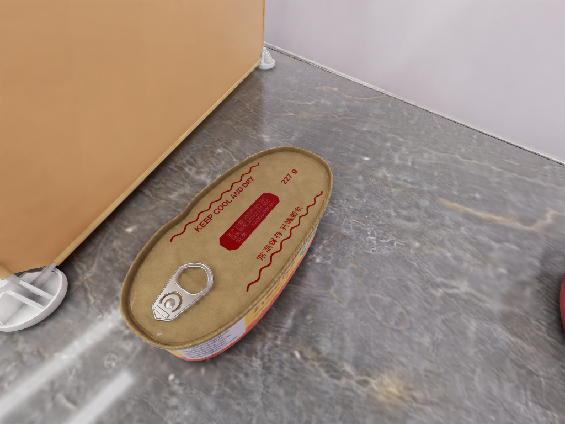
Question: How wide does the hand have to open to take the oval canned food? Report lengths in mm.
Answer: about 74 millimeters

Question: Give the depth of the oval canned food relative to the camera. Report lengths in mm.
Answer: about 142 millimeters

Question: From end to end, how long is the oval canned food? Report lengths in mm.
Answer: about 152 millimeters

